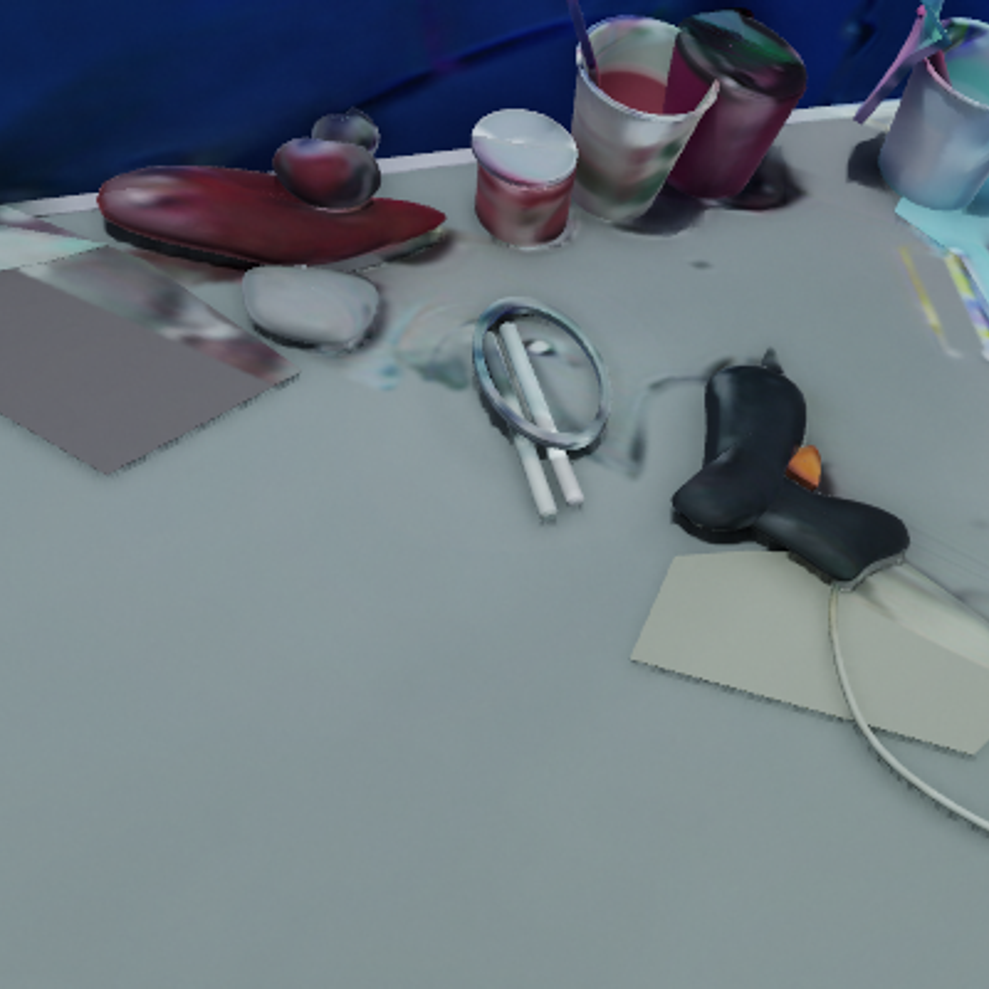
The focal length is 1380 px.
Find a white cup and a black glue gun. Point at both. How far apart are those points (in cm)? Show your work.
White cup: pixel (626, 63), depth ≈ 71.4 cm
Black glue gun: pixel (844, 537), depth ≈ 63.5 cm
Offset in the image plane ≈ 26.4 cm
Depth offset = 71.4 − 63.5 = 7.9 cm
Straight-line distance = √(offset in the image plane² + depth offset²) = √(26.4² + 7.9²) = 27.6 cm
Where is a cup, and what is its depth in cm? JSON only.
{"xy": [940, 142], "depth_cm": 75.9}
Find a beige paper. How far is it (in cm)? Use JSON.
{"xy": [911, 651], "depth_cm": 62.9}
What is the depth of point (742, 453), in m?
0.639
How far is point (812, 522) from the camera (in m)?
0.635
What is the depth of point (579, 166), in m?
0.710
